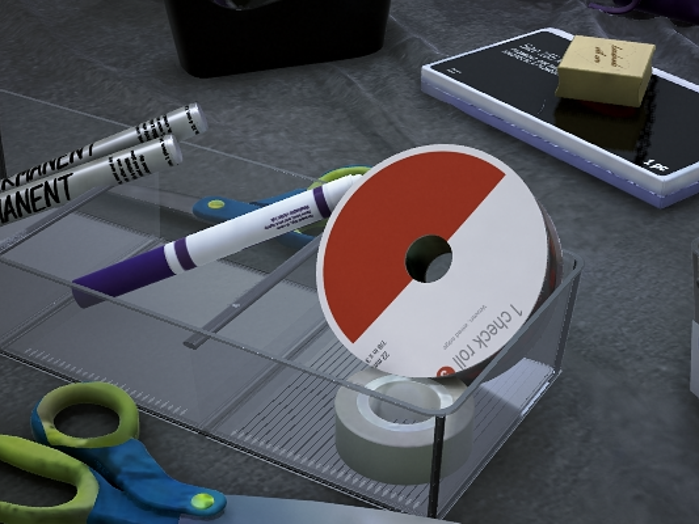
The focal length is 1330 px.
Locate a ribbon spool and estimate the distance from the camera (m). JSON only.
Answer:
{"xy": [509, 284], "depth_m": 0.517}

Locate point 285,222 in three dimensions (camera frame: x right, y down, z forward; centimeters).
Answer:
(-2.8, -1.7, 57.6)

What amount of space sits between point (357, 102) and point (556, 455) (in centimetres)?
34.0

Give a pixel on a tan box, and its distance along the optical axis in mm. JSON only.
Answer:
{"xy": [590, 59], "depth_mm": 757}

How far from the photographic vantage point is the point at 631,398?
21.70 inches

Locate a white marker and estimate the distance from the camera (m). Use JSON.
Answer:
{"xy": [199, 245], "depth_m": 0.582}

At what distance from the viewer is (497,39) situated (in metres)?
0.896

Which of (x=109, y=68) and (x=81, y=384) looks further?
(x=109, y=68)

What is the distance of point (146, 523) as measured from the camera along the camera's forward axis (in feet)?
1.559

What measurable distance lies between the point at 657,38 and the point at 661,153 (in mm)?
208

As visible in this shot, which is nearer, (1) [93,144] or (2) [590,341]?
(2) [590,341]

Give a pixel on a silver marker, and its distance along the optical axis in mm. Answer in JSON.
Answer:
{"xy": [106, 168], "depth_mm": 607}

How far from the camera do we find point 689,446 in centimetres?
52.4

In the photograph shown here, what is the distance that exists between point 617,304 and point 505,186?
11.4 cm

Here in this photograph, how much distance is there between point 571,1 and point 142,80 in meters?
0.315

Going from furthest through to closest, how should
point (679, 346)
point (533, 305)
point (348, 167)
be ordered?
1. point (348, 167)
2. point (679, 346)
3. point (533, 305)

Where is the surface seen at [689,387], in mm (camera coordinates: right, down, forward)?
(143, 53, 555)

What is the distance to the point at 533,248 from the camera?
51.7cm

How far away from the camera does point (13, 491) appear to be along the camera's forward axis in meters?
0.500

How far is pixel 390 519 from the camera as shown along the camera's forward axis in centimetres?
47.6

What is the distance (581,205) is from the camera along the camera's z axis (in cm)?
69.4
